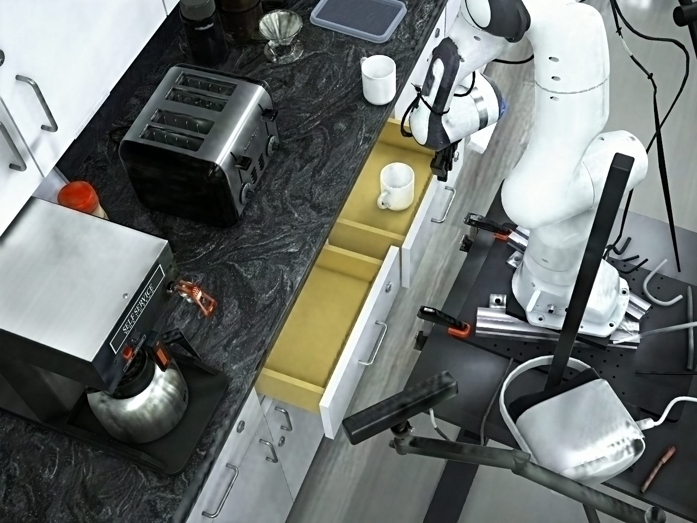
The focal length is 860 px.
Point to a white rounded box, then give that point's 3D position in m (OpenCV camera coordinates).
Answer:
(564, 417), at (0.331, 0.239, 1.311)

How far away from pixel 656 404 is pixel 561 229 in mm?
403

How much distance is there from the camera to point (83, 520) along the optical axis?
1491 mm

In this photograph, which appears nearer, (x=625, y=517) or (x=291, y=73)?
(x=625, y=517)

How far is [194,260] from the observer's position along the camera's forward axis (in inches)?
70.46

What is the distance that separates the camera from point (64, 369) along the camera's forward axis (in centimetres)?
123.8

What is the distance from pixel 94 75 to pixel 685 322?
1.196m

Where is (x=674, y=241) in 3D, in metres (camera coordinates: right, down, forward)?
(0.654, -0.040, 1.716)

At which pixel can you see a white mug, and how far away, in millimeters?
(384,84), 1952 millimeters

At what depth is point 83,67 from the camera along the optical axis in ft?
4.417

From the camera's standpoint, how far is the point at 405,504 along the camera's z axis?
235.9cm

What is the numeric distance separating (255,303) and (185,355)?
18.6 cm

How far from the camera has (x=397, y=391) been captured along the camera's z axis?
8.373ft

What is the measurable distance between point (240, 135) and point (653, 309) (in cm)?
90.1

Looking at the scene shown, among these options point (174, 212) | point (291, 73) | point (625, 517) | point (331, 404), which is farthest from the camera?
point (291, 73)

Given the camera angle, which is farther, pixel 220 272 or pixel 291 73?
pixel 291 73

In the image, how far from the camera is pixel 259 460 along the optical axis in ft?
6.116

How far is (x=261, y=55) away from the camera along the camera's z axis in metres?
2.131

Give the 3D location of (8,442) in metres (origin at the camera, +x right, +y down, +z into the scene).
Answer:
(-0.628, 0.333, 1.582)
